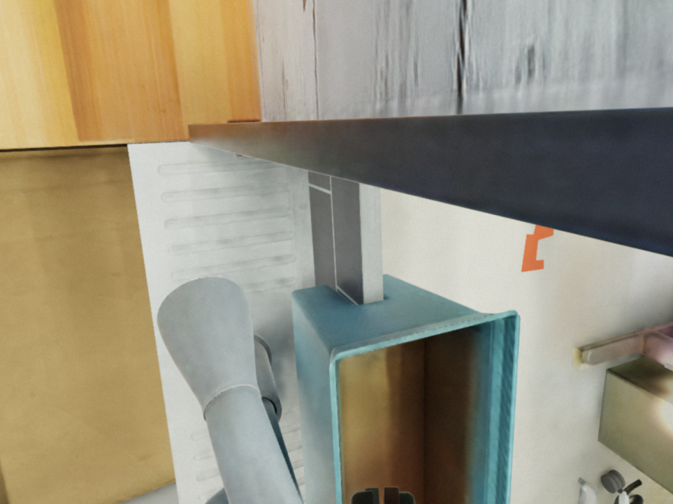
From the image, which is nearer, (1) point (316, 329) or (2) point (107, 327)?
(1) point (316, 329)

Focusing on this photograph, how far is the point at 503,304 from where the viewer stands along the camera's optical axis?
3.954 ft

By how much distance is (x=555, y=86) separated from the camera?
0.269 ft

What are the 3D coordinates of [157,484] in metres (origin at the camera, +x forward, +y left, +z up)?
(0.455, 0.168, -0.219)

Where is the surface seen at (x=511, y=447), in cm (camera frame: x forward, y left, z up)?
(24.5, -9.5, -10.6)

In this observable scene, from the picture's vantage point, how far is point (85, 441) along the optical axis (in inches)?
16.55

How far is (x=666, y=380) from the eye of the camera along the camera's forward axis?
4.446 feet

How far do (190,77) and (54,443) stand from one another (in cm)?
32.8

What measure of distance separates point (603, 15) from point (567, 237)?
1.313 metres

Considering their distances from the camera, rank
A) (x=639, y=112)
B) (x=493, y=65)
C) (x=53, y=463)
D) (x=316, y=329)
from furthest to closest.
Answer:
(x=53, y=463) > (x=316, y=329) > (x=493, y=65) > (x=639, y=112)

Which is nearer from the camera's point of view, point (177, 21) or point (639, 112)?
point (639, 112)

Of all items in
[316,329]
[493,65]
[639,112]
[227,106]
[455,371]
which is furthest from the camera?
[227,106]

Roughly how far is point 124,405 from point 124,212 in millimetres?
175

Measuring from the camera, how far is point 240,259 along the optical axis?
33.6 centimetres

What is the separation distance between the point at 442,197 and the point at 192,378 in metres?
0.138

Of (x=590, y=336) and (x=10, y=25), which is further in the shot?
(x=590, y=336)

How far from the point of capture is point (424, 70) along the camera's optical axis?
123 mm

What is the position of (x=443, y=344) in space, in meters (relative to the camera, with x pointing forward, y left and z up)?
(0.268, -0.064, -0.055)

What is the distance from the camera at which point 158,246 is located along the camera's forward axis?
1.030 ft

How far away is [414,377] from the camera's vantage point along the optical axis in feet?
0.942

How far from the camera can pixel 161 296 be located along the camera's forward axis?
0.323m

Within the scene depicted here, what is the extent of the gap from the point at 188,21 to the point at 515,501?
160.5 cm
